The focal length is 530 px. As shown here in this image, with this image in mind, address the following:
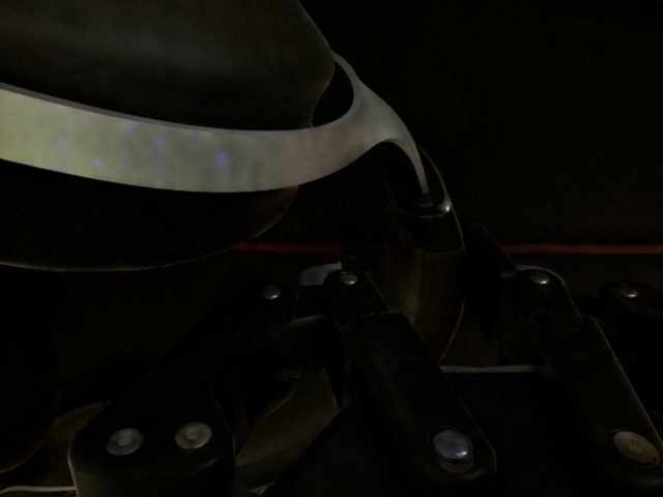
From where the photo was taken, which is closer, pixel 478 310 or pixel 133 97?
pixel 133 97

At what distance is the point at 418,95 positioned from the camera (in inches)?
6.87

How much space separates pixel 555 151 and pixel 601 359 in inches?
4.58

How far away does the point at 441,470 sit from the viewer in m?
0.069

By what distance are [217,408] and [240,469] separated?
0.142 meters

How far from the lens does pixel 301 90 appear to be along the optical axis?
0.095m

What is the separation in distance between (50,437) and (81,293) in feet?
0.198

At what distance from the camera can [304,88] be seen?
95mm

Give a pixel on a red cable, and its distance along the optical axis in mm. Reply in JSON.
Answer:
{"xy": [651, 249], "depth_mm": 214}

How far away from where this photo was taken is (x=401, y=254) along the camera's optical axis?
0.163 meters

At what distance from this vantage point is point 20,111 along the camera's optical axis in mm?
65

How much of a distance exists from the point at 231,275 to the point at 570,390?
0.159 metres

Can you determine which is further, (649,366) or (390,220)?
(390,220)

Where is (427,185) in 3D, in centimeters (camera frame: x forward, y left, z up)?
(14.3, -2.6, 1.7)

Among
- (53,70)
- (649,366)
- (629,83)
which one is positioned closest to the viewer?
(53,70)

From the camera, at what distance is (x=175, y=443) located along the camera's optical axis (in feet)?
0.264

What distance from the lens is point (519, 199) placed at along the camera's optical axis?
0.202 m

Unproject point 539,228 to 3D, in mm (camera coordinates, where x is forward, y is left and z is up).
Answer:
(211, -83, 8)
